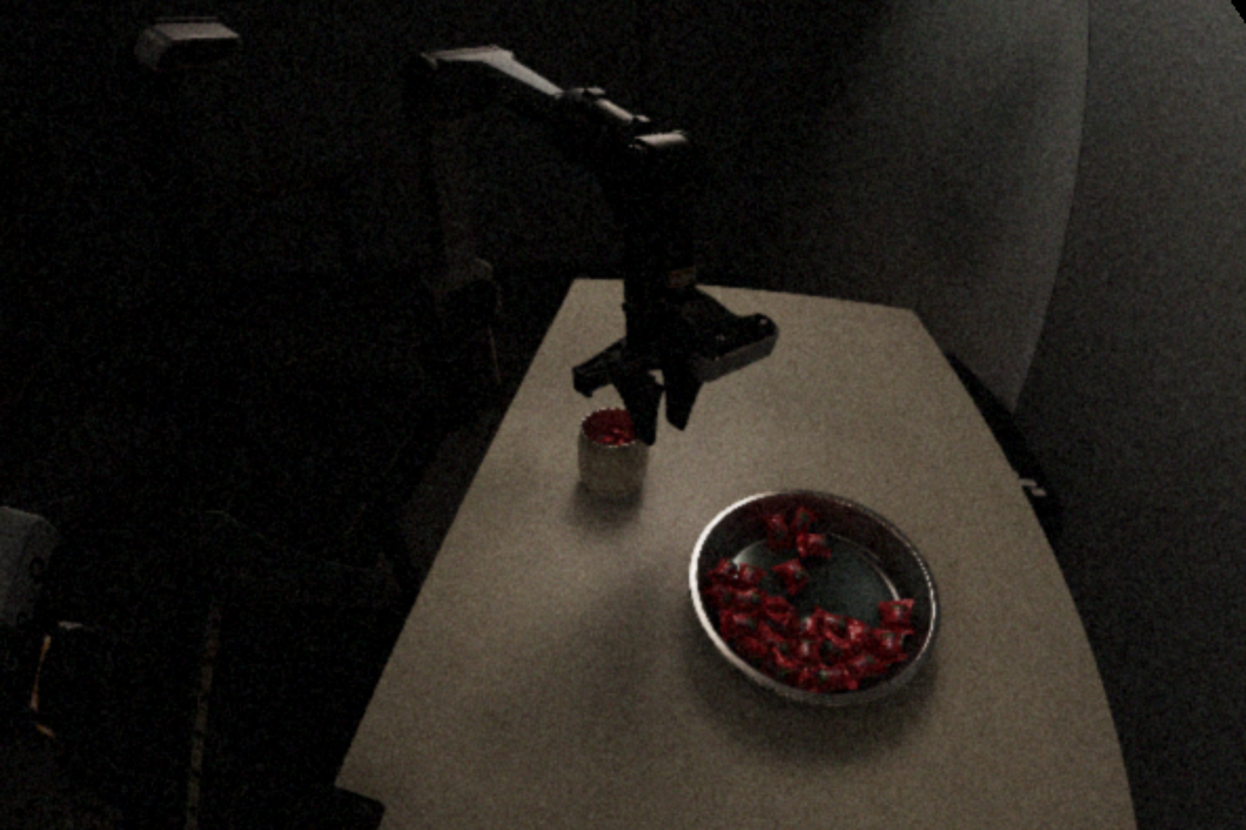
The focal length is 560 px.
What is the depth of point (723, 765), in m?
0.35
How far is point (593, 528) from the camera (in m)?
0.55
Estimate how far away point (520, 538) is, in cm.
54.6
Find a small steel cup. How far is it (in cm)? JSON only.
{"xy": [604, 461], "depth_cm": 54.4}
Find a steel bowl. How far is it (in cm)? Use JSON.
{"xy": [858, 578], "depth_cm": 46.9}
